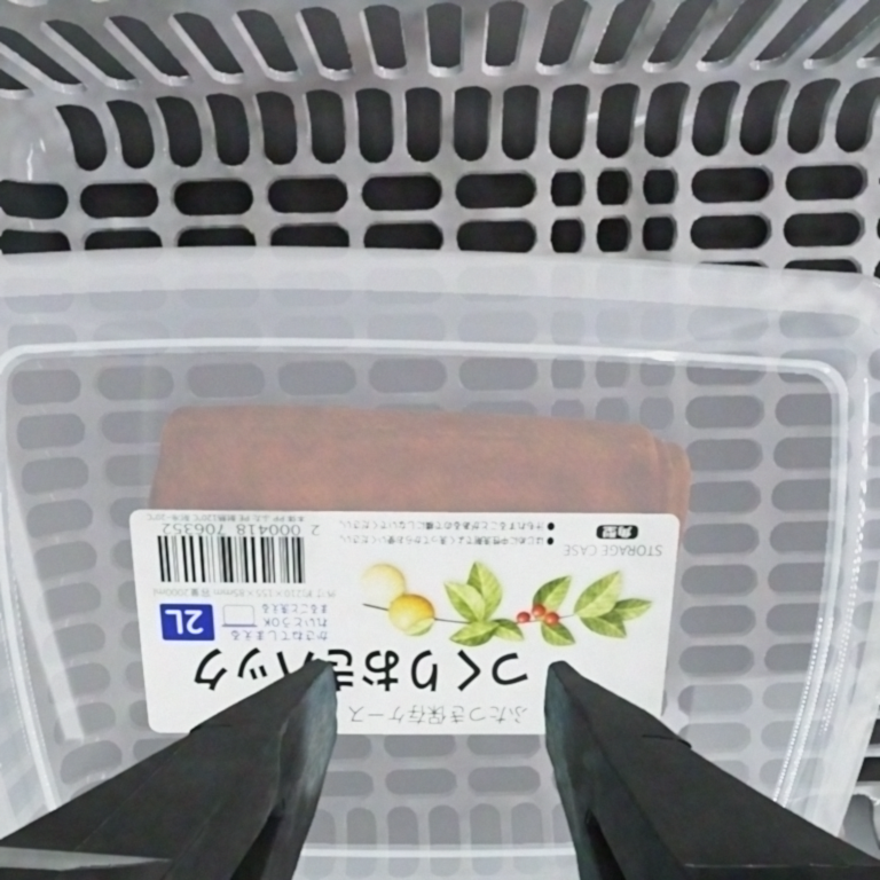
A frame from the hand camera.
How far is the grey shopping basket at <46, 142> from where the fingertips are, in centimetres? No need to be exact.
20 centimetres
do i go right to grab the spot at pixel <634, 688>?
yes
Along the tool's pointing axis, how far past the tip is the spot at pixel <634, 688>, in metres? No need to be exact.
0.04 metres
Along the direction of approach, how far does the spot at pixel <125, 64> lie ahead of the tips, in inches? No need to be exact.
4 inches
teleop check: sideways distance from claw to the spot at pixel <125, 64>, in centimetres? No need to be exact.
left 8 centimetres
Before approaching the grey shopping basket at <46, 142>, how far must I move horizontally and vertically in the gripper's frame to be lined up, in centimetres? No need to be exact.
left 12 centimetres, up 12 centimetres
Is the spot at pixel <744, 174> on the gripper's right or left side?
right
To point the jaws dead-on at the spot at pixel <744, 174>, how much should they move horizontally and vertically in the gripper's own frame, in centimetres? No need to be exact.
right 10 centimetres, up 11 centimetres
